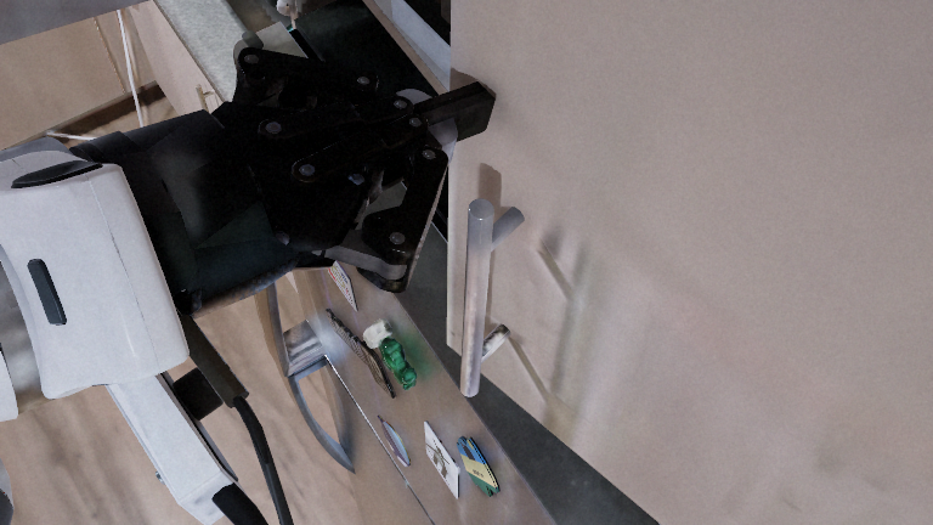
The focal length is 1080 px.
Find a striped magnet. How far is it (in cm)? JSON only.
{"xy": [482, 469], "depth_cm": 84.3}
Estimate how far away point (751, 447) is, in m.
0.528
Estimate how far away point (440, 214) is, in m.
0.880
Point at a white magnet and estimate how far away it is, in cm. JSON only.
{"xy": [436, 446], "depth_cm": 96.8}
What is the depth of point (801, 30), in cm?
32.7
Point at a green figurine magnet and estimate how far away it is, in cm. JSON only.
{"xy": [403, 376], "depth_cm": 87.8}
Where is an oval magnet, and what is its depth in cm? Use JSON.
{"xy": [388, 428], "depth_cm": 116.9}
